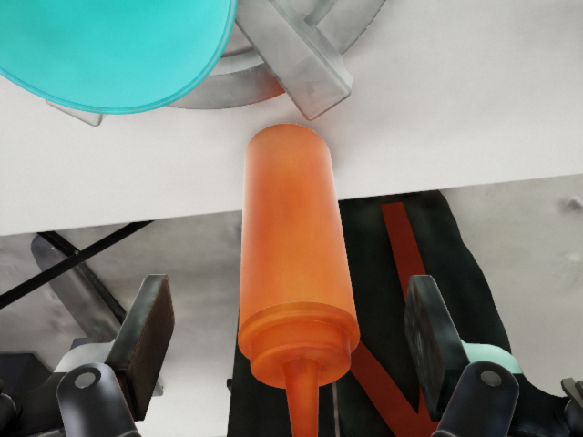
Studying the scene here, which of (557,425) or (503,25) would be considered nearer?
(557,425)

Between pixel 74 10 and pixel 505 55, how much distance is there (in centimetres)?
13.5

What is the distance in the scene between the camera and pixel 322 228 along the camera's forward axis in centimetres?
14.4

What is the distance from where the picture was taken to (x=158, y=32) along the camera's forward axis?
10.2 centimetres

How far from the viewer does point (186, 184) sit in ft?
0.662

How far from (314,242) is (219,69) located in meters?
0.067

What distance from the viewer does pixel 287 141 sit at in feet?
0.558

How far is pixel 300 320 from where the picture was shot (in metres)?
0.123

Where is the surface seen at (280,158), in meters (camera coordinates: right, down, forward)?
(-0.004, -0.021, 0.164)

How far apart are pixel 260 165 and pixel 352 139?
0.042 meters

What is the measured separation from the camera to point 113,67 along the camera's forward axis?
3.64 inches

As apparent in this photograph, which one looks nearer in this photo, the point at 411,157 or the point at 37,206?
the point at 411,157

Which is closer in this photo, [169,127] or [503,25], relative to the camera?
[503,25]

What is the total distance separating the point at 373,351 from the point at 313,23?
0.482m

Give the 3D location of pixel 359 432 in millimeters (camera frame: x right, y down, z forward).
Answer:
(75, 236, 507)

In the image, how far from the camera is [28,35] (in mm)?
86

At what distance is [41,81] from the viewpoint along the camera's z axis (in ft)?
0.273

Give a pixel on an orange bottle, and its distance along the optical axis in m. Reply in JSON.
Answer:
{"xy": [281, 224], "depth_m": 0.143}
